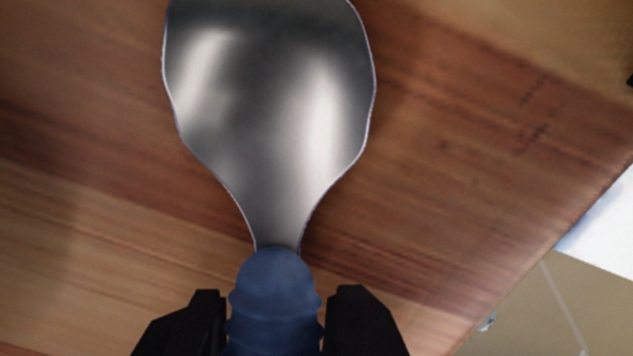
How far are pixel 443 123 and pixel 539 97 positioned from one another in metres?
0.017

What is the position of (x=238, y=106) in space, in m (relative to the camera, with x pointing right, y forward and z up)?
(-0.013, 0.082, 0.012)

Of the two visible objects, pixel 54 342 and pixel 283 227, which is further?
pixel 54 342

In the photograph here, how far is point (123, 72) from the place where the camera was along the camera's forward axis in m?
0.091

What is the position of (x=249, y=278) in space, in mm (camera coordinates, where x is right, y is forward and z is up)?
(-12, 88, -17)

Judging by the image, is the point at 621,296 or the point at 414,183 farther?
the point at 621,296

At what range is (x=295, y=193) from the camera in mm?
87

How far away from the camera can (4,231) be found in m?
0.112

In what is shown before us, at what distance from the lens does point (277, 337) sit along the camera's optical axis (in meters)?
0.089

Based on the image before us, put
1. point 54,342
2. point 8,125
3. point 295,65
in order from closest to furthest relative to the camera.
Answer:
point 295,65
point 8,125
point 54,342

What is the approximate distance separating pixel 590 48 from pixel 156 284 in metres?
0.103

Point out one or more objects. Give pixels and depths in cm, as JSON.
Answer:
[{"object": "blue handled spoon", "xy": [281, 85], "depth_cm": 8.0}]

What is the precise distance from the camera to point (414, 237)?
10.9cm

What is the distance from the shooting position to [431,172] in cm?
10.0

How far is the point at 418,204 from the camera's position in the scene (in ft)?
0.343

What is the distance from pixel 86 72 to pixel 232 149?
1.26 inches

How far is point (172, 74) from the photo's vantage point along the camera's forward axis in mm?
76
